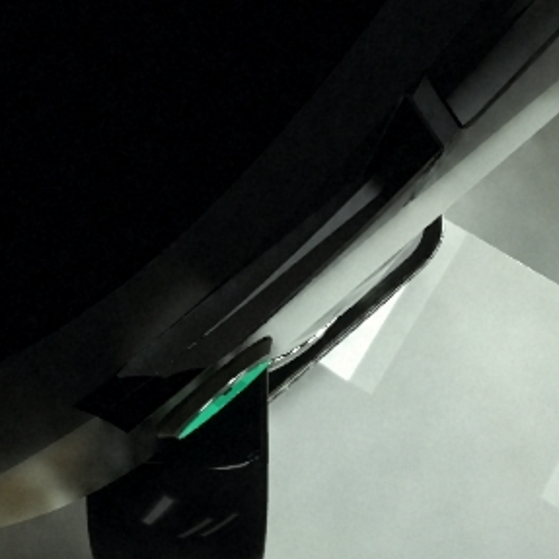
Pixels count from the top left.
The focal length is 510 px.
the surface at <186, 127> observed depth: 2.3 in
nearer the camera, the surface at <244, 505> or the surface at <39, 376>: the surface at <39, 376>
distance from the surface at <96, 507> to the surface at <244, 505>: 0.9 in
